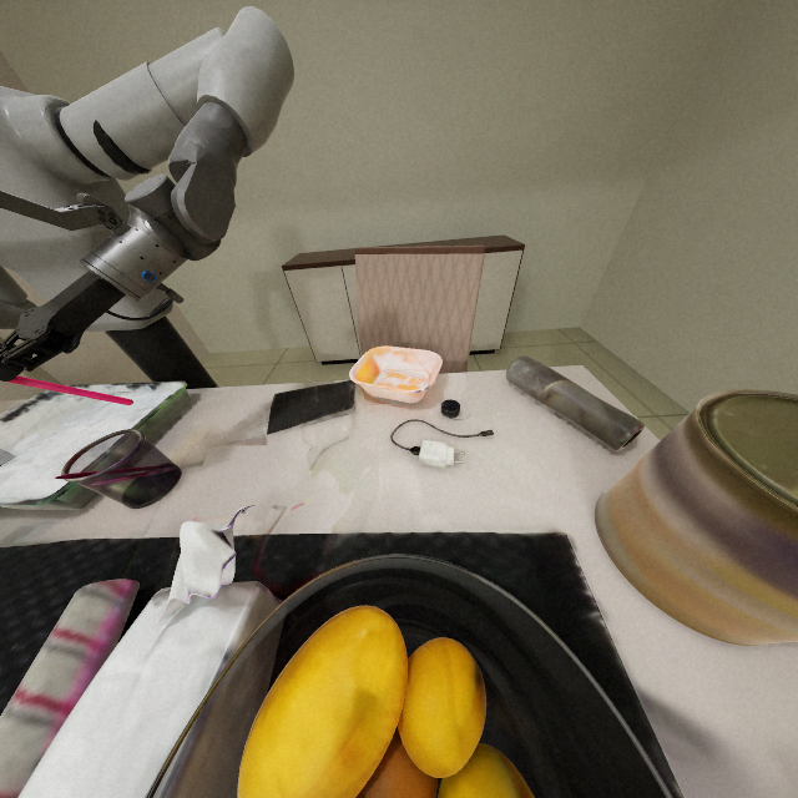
Give me the width of the grey cylinder at (560, 400), please.
6.1 cm
Is the mango at (444, 703)'s width under 9 cm? Yes or no?
yes
How far is it from the large mango at (298, 751) over to the black sheet at (326, 400)?
46.0 cm
The mango at (444, 703) to the pink pen at (105, 397), how far?
51.2 cm
How far away from the viewer does the large mango at (298, 751) sit?
14.5 cm
The black sheet vs the grey cylinder at (560, 400), which is nearer the lens?
the grey cylinder
Okay, the pink pen at (105, 397) versus the mango at (444, 703): which one's closer to the camera?
the mango
